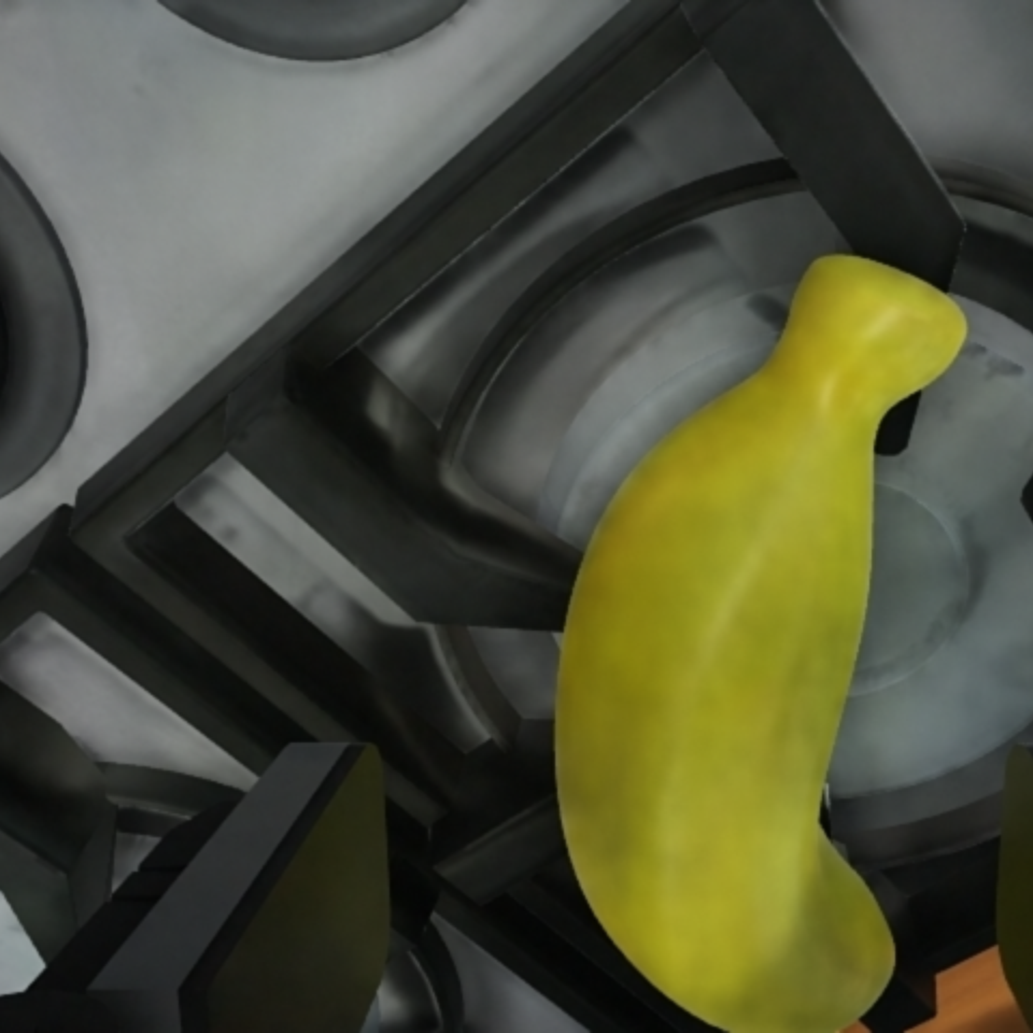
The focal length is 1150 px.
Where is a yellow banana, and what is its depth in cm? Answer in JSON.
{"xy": [732, 734], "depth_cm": 10.4}
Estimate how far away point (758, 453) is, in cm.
10.3
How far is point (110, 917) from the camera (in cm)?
7.7
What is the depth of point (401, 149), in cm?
12.7
